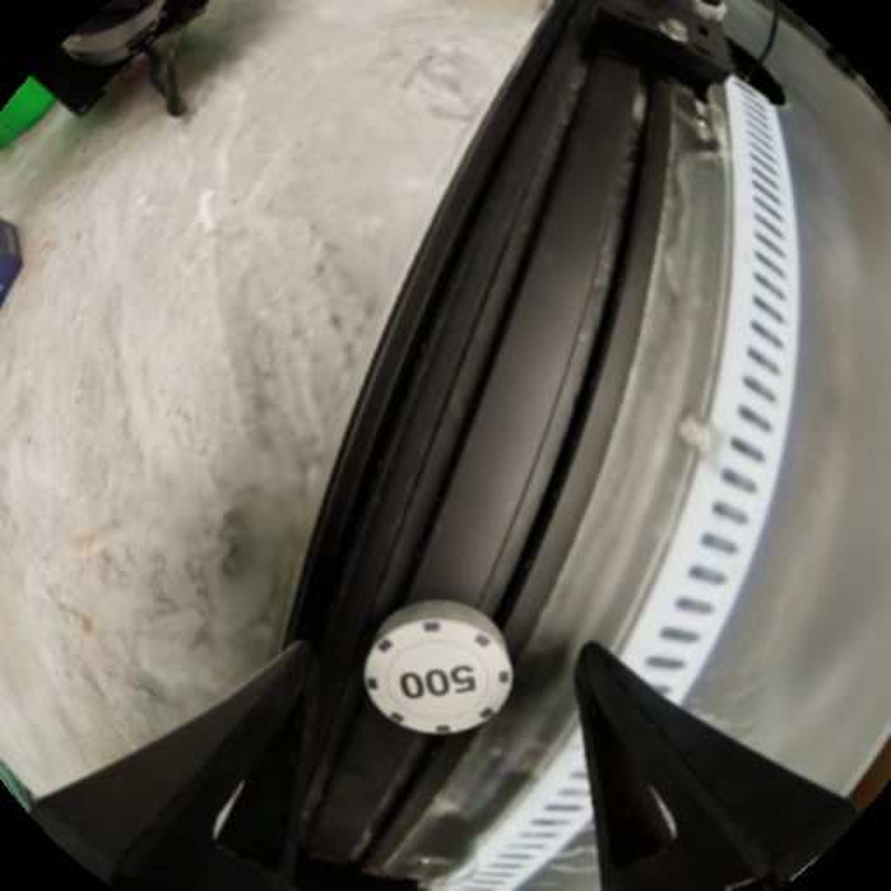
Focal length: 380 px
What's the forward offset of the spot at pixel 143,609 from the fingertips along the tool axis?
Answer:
0.013 m
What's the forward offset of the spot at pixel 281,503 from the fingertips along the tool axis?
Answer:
0.029 m
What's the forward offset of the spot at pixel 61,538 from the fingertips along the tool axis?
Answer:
0.021 m
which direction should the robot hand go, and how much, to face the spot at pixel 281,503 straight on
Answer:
0.049 m to the left, then 0.033 m up
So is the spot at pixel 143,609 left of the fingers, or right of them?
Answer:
left
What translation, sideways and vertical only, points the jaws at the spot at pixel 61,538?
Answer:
0.171 m to the left, then 0.010 m up
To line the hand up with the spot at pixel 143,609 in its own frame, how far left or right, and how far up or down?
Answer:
0.116 m to the left, then 0.010 m down
